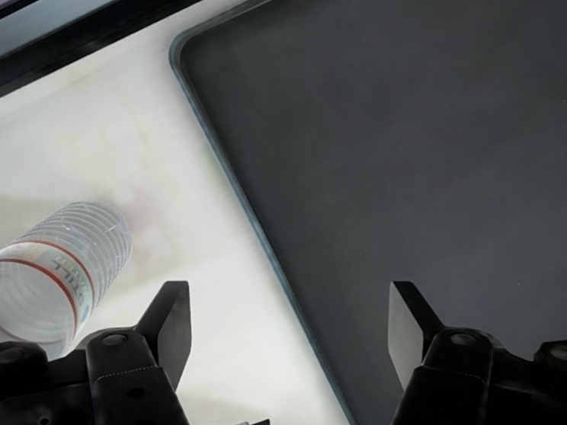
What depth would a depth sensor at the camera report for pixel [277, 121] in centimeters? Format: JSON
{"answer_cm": 37.3}
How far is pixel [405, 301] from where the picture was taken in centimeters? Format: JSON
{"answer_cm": 13.7}
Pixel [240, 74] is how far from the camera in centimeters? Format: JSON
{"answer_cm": 36.4}
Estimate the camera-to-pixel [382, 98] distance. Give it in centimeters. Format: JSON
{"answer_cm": 37.2}
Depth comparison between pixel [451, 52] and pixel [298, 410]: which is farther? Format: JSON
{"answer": "pixel [298, 410]"}
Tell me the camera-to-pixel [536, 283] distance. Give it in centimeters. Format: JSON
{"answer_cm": 41.3}
